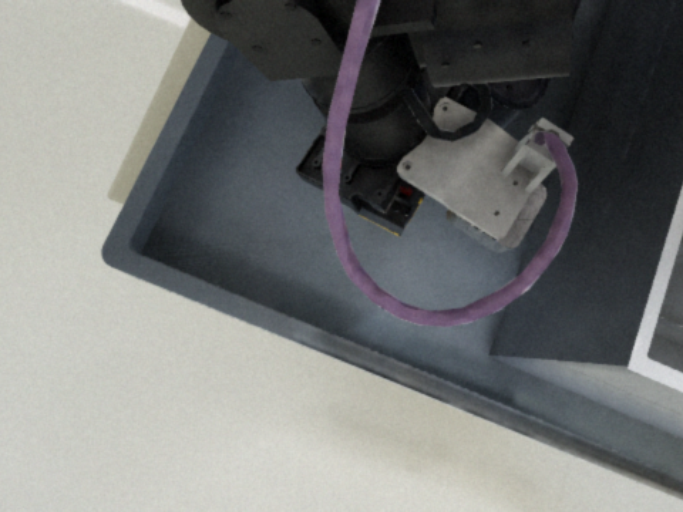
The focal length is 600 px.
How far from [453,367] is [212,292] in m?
0.179

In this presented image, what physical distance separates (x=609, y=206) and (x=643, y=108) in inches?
2.56

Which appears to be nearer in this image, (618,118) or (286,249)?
(618,118)

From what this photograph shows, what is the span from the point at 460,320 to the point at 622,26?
333mm

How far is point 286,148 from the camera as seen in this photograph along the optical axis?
1.457ft

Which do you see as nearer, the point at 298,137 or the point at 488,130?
the point at 488,130

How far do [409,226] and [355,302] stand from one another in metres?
0.069

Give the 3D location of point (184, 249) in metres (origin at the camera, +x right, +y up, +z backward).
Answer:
(-0.108, 0.004, -0.425)

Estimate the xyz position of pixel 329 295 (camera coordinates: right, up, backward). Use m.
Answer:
(-0.009, -0.028, -0.432)

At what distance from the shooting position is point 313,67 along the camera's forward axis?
0.747 ft

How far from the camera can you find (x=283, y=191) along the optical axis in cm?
43.9

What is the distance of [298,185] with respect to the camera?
0.441 m

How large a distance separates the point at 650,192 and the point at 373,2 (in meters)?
0.191

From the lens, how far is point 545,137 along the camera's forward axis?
0.287 m

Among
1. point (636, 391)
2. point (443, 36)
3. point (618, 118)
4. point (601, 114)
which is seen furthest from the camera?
point (601, 114)

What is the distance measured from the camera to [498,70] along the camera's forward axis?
245mm

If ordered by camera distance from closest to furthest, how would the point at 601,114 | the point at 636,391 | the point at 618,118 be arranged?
1. the point at 636,391
2. the point at 618,118
3. the point at 601,114

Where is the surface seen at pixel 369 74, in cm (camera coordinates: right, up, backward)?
(1.2, 7.9, -26.4)

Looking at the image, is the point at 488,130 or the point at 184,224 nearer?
the point at 488,130

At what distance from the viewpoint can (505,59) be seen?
9.41 inches

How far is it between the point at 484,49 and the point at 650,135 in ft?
0.476

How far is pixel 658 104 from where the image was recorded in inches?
13.06

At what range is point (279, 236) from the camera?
17.09 inches
